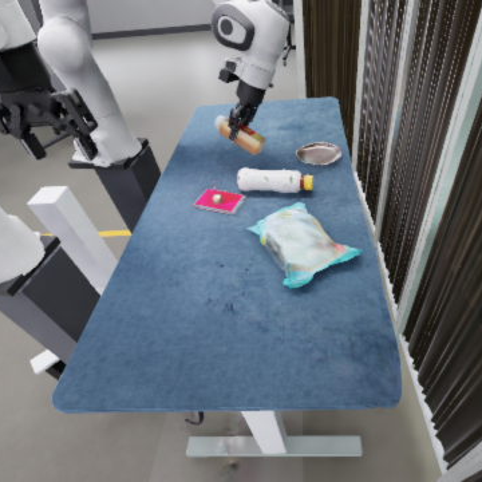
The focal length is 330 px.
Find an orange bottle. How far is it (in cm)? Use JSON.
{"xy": [255, 147], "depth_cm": 96.0}
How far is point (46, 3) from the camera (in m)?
0.845
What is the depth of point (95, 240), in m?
1.096
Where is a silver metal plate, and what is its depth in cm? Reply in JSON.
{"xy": [319, 153], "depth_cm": 106.0}
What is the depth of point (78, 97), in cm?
46.6
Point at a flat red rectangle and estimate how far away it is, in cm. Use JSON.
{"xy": [233, 198], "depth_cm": 91.5}
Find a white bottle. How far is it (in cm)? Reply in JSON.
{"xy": [277, 178], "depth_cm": 88.7}
